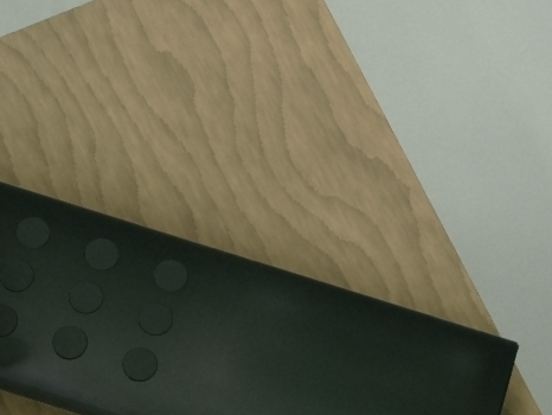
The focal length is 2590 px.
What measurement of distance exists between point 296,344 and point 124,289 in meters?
0.035

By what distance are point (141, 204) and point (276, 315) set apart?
51 mm

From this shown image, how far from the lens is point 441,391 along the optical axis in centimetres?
49.5

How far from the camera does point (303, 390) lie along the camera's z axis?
49.3 cm

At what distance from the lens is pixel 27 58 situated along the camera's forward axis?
54.9 cm

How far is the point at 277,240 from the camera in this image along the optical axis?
0.533m

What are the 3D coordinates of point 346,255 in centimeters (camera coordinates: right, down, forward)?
(1.4, 1.0, 53.2)

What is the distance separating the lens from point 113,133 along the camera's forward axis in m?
0.542

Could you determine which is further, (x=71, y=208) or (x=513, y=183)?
(x=513, y=183)

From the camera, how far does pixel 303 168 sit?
54.0 centimetres

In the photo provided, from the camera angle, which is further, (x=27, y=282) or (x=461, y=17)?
(x=461, y=17)

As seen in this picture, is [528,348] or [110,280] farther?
[528,348]

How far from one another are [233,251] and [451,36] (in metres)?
0.216

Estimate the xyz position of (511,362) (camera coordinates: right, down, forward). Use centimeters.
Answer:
(4.5, 3.0, 50.0)

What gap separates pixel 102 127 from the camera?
54.3 centimetres

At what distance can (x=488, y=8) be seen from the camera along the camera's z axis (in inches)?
28.95

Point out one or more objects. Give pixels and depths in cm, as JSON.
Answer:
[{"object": "black remote control", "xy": [66, 319], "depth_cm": 49.5}]

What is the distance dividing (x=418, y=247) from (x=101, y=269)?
0.072 metres
